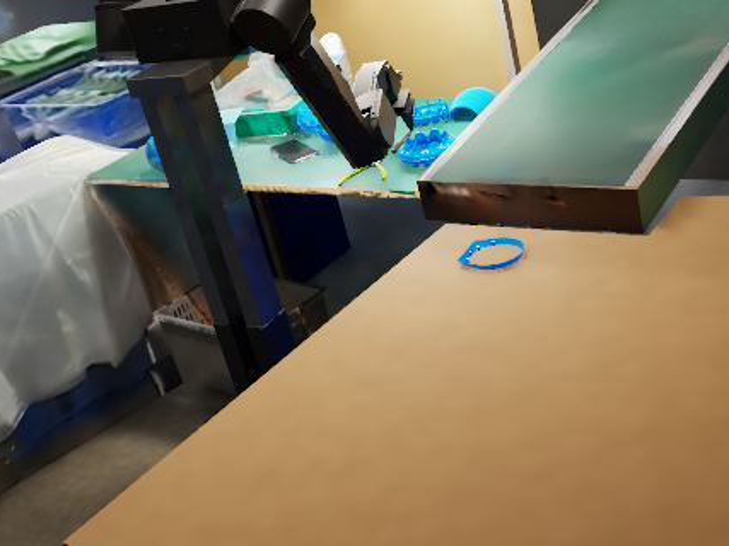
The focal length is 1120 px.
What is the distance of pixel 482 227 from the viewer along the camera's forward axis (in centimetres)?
221.2

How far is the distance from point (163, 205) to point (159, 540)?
1.94 m

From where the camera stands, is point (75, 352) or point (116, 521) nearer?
point (116, 521)

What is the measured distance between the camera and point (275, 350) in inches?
95.66

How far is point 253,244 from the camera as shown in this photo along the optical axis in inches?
92.85

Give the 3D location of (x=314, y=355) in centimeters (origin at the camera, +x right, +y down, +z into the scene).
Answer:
(-8.4, 14.1, 190.2)

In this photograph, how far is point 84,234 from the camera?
3.23m

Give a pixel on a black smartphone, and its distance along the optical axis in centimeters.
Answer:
(296, 156), 288.1 centimeters

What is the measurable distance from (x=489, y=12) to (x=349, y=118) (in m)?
0.73

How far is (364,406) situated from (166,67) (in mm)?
908

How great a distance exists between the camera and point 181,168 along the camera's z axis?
230.9cm

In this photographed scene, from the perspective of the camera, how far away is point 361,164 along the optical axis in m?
2.40

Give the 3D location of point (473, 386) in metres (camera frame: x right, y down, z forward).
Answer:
(0.166, 0.172, 1.690)

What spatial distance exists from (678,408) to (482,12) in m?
1.60

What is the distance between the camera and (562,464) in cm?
146.3

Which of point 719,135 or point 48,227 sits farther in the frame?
point 719,135

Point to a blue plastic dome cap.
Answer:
[478, 103]

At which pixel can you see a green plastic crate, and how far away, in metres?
[255, 123], 3.125 metres

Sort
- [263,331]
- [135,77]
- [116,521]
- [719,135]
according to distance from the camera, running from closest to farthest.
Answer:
1. [116,521]
2. [135,77]
3. [263,331]
4. [719,135]

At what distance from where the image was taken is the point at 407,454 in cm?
157.2
